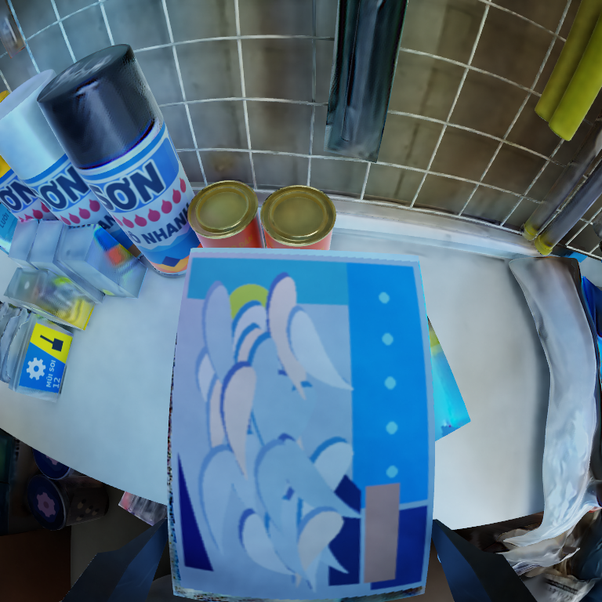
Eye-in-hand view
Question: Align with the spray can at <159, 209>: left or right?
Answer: Left, judging by the image.

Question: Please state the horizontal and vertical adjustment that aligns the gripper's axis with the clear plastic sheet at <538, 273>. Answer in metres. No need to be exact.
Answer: Move the gripper 0.25 m to the right and 0.11 m up.

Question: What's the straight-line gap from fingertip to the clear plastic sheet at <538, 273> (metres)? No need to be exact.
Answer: Close to 0.31 m.

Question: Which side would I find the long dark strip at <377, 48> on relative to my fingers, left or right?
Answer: Going by the photo, right.

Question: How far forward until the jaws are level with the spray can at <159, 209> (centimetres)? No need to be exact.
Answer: 9 cm along the approach axis.

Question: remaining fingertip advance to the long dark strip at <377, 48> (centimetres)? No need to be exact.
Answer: Around 3 cm to go.

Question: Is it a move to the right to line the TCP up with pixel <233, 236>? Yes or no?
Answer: no

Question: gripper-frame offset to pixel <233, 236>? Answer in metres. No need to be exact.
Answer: The hand-frame displacement from the fingertips to pixel <233, 236> is 0.05 m to the left, 0.13 m up and 0.11 m forward.

